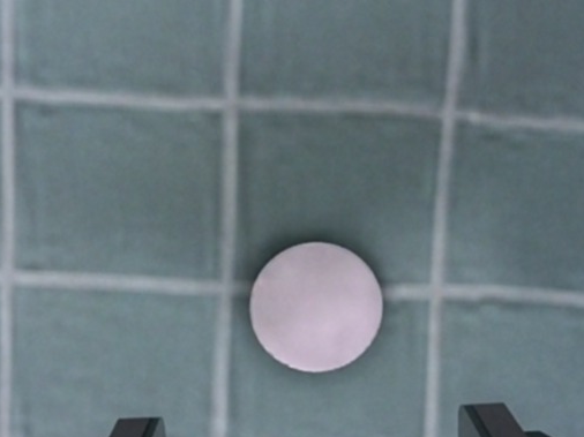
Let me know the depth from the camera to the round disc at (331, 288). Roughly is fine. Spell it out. Twenty centimetres.
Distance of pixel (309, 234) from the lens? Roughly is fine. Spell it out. Twenty-one centimetres.
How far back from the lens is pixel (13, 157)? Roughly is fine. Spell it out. Twenty centimetres.
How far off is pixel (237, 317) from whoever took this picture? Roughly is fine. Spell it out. Twenty-one centimetres.
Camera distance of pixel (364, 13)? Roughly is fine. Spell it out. Twenty centimetres.
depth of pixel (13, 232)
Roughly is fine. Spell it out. Twenty-one centimetres.
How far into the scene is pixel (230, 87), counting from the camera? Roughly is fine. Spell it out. Twenty centimetres.
